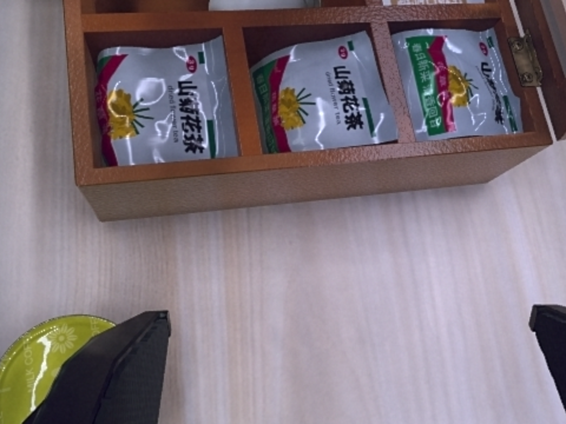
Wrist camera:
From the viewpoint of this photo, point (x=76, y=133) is 18.5 cm away.
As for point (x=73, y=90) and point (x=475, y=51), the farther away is point (x=475, y=51).
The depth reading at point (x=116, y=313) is 21.9 cm.
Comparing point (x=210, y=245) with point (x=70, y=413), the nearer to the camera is point (x=70, y=413).
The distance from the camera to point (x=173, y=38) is 21.0 cm.
